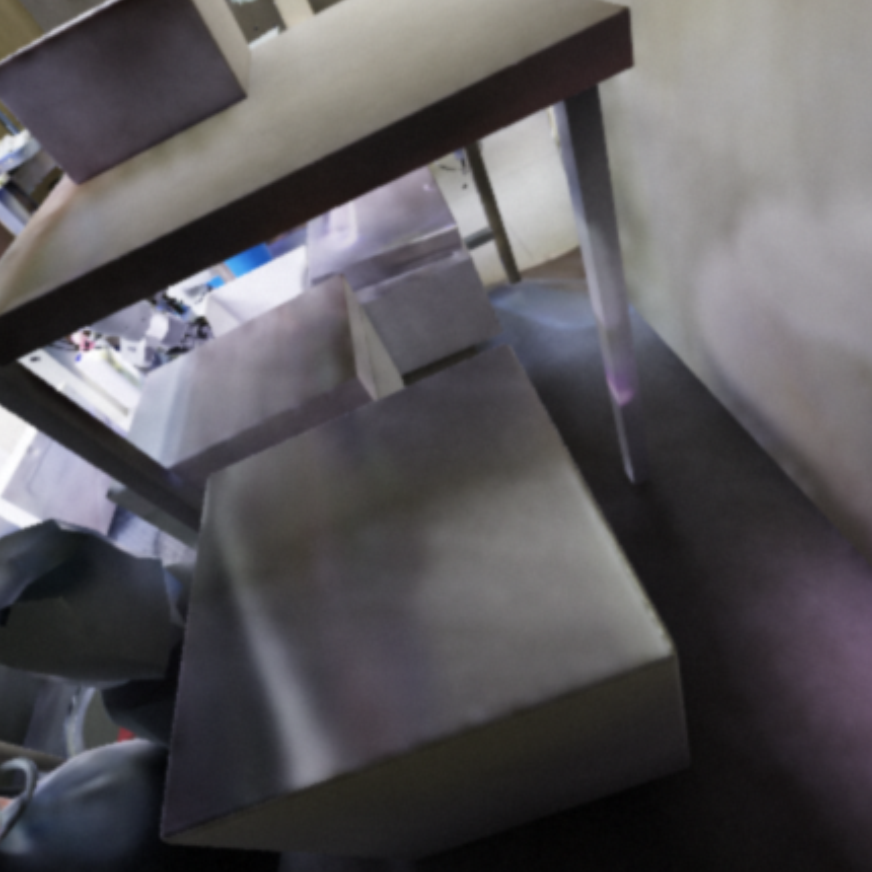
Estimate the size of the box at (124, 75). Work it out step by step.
Actual size: about 39.8 cm
Endpoints: (25, 129), (234, 18)
Apparent size = sqrt((234 - 25)^2 + (129 - 18)^2) = 237 px
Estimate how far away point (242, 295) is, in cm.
137.3
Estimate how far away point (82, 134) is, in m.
0.771
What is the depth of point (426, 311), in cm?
107.9
